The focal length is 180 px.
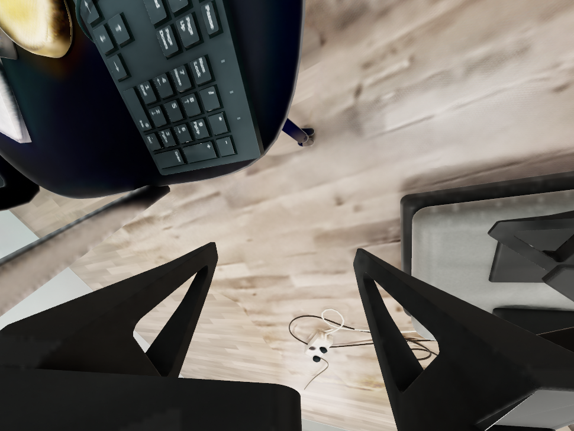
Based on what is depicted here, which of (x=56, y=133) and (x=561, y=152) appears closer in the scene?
(x=56, y=133)

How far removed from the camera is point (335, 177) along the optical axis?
2.024ft

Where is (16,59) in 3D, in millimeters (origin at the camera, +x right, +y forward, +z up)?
(-309, 187, 178)

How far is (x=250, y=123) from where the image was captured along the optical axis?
147 millimetres

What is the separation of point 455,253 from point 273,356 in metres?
1.46

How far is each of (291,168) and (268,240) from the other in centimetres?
35.9

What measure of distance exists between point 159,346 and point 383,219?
698 mm

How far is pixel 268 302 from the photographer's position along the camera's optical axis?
3.471 feet

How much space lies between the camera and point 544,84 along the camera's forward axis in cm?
41.2

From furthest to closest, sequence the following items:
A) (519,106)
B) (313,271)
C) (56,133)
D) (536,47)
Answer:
(313,271) → (519,106) → (536,47) → (56,133)

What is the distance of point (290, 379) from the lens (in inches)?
58.71

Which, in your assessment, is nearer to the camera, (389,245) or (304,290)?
(389,245)

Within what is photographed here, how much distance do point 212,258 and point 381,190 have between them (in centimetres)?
62.3

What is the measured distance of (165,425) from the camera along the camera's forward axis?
30mm

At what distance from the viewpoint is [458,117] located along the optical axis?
471 millimetres

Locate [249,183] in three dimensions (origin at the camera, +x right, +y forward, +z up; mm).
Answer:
(-156, 708, 130)

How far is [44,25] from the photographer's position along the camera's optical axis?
14.3cm
